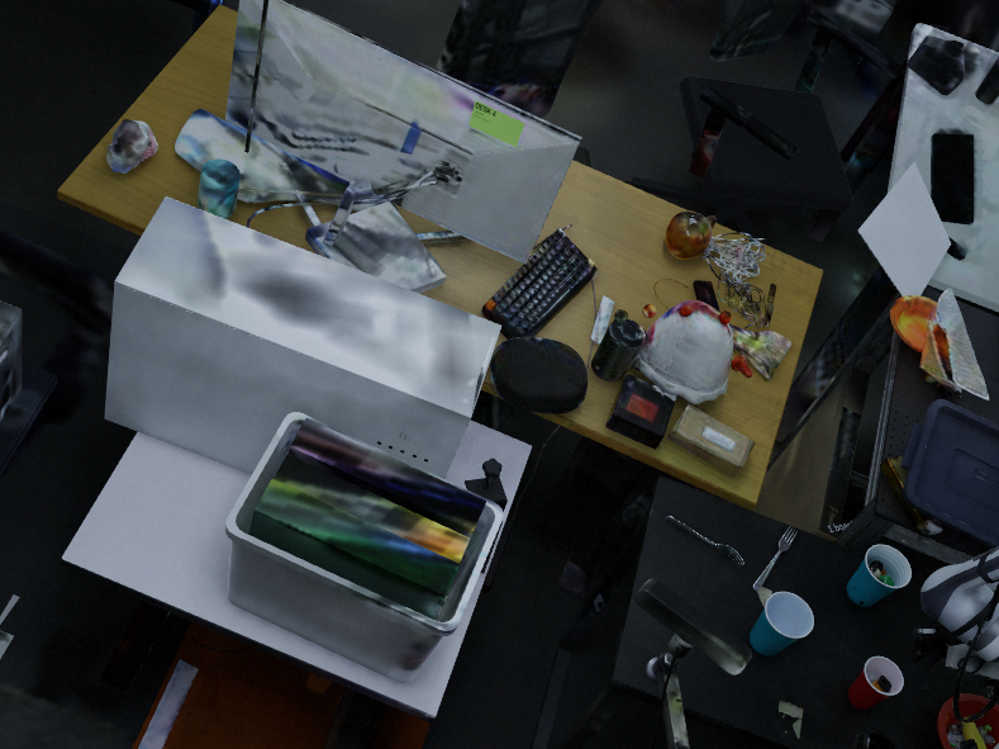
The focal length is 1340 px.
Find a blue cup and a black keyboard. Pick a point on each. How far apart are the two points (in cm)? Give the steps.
Blue cup: at (898, 574), depth: about 264.8 cm
Black keyboard: at (559, 265), depth: about 296.7 cm
Difference across the image: about 91.1 cm
Depth difference = 296.7 - 264.8 = 31.9 cm
Straight-line distance = sqrt(difference across the image^2 + depth difference^2) = sqrt(91.1^2 + 31.9^2) = 96.5 cm
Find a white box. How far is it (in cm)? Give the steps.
Location: (309, 347)
Edges: (112, 298), (464, 434)
Size in the image = sqrt((464 - 112)^2 + (434 - 298)^2) = 377 px
True size: about 66.4 cm
Distance from the camera = focal length * true size / size in the image = 1340 * 66.4 / 377 = 236.0 cm
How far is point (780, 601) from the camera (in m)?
2.540
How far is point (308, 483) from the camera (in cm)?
230.2
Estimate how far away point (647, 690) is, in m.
2.472
